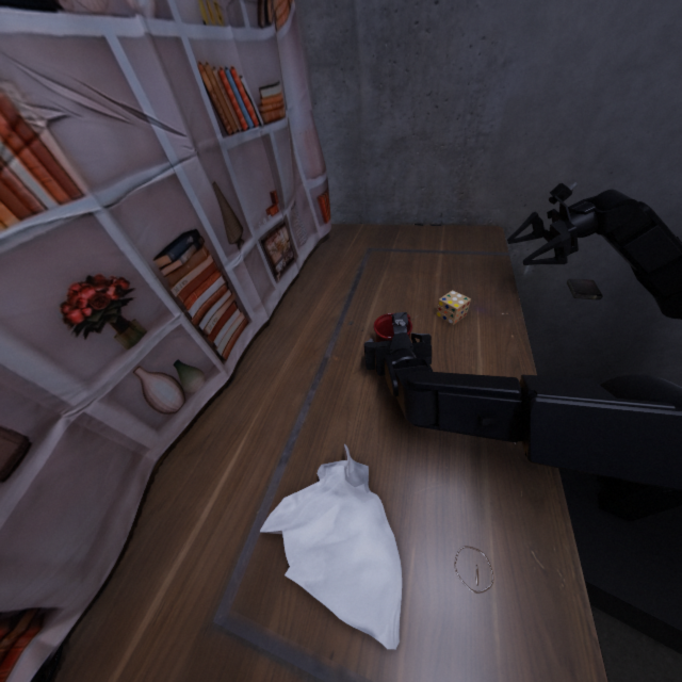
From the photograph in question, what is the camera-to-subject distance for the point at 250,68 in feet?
1.953

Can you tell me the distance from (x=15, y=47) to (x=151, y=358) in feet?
1.253

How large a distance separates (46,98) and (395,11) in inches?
36.94

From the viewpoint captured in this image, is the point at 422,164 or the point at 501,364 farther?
the point at 422,164

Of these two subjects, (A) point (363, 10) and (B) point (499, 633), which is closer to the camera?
(B) point (499, 633)

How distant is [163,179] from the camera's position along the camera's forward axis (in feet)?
1.460

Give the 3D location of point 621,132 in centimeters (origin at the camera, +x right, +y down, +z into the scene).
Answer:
(82.5, -61.2, 78.8)

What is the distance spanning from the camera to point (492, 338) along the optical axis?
0.660 metres

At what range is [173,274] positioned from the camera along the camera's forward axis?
47.7 centimetres

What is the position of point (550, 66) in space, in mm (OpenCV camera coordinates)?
(580, -760, 743)

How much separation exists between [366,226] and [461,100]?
1.646 feet

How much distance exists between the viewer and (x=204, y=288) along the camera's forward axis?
55.0 cm

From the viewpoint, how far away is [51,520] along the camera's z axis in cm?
33.4

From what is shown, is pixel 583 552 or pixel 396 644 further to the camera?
pixel 583 552

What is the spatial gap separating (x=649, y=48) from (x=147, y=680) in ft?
5.200

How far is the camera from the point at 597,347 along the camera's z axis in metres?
1.286

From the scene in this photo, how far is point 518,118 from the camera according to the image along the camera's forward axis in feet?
2.730
